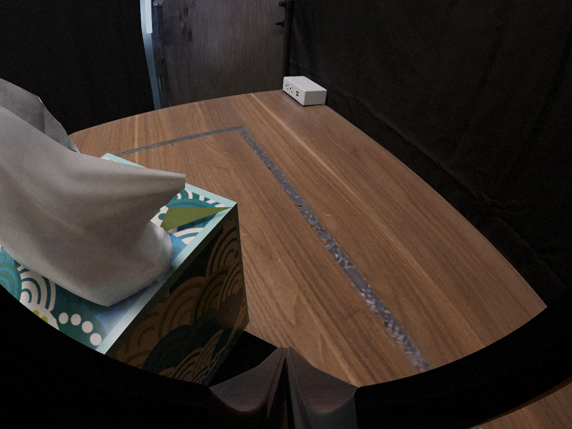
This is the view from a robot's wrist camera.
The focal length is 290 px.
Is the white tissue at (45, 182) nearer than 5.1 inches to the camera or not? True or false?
true

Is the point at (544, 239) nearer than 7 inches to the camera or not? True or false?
false

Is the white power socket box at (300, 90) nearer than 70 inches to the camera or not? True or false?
true

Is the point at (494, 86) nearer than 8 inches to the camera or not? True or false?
false

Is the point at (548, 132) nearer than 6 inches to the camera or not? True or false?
false

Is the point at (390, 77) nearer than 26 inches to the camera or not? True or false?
true

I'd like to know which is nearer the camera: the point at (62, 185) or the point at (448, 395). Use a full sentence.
Measured from the camera, the closer of the point at (62, 185) and the point at (448, 395) is the point at (448, 395).

